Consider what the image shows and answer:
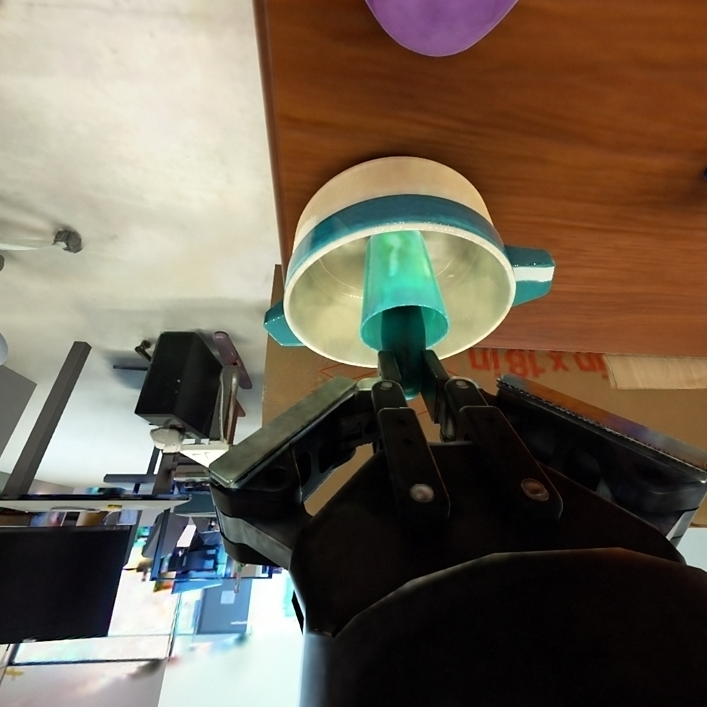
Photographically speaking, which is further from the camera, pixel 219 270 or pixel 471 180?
pixel 219 270

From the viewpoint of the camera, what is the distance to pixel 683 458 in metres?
0.084

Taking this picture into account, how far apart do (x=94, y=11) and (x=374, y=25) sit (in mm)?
935

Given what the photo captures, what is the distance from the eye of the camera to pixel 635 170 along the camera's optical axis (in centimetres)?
17.7

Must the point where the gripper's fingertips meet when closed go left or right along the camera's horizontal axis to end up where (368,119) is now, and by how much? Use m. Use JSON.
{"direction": "left", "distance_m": 0.020}

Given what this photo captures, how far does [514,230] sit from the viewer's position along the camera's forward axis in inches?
8.28

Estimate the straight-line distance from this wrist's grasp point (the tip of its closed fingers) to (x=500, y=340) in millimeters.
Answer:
193

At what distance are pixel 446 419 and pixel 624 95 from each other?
164 mm

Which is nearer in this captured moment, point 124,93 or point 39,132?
point 124,93

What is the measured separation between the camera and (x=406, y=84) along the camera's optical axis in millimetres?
142

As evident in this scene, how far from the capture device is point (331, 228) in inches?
5.70

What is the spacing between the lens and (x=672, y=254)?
230 mm

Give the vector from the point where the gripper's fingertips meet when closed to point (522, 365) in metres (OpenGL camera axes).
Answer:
(0.160, -0.006, -0.193)

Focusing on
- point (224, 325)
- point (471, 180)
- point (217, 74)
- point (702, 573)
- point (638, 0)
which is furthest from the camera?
point (224, 325)

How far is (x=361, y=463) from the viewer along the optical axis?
0.320 meters

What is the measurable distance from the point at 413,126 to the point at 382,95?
20 mm

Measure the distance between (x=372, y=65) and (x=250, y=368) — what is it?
6.506ft

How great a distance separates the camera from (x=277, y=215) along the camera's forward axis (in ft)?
0.669

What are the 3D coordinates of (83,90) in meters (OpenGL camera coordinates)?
(-0.631, 0.615, -0.776)

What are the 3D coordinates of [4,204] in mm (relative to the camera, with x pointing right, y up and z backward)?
(-1083, 462, -1028)

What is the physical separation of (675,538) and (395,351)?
0.114m

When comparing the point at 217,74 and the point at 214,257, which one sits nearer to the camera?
the point at 217,74

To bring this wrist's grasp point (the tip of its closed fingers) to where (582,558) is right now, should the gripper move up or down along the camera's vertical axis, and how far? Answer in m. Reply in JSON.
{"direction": "down", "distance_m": 0.018}

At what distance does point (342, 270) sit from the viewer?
23.4 centimetres

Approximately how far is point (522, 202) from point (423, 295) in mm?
91

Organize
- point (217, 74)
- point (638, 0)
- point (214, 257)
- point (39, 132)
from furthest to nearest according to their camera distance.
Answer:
point (214, 257)
point (39, 132)
point (217, 74)
point (638, 0)

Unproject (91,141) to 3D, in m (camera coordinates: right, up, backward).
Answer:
(-0.691, 0.558, -0.873)
